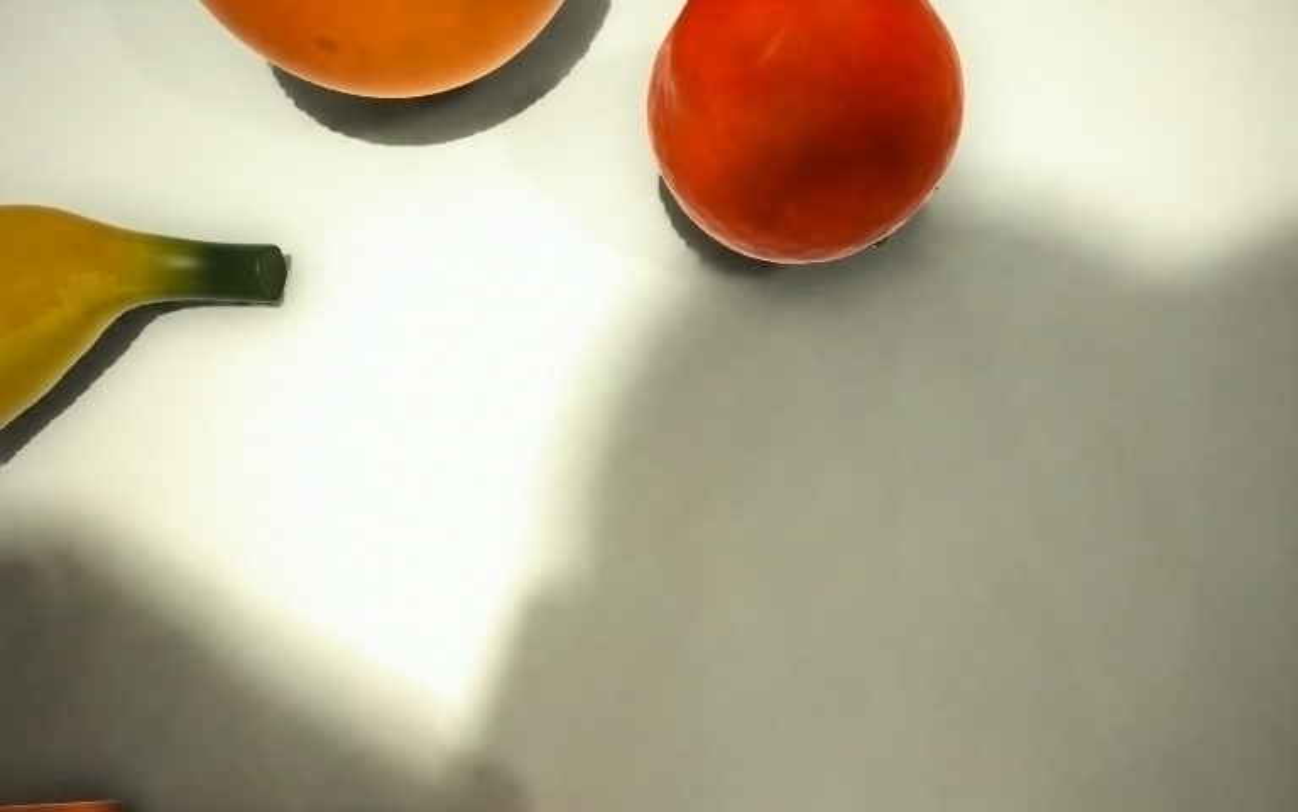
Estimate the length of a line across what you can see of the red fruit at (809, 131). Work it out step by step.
Actual span ≈ 4.4 cm
Opposite edges: (649, 131), (961, 131)
Span in pixels = 961 - 649 = 312 px
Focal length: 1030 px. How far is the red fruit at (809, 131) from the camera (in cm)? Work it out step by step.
Depth = focal length * actual span / span in pixels = 1030 * 4.4 / 312 = 14.5 cm
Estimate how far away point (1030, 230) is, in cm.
16.6
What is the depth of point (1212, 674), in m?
0.141
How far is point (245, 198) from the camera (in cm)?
19.2
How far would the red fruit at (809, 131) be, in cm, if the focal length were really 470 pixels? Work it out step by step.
Depth = focal length * actual span / span in pixels = 470 * 4.4 / 312 = 6.6 cm
